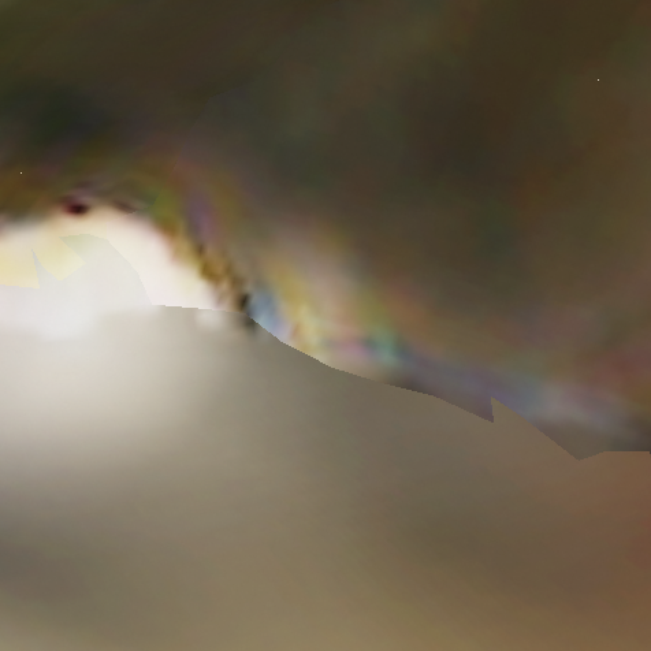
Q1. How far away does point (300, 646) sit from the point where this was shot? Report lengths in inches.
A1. about 4.5in

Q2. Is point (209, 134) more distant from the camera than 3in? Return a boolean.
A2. true

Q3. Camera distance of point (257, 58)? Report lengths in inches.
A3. about 5.1in

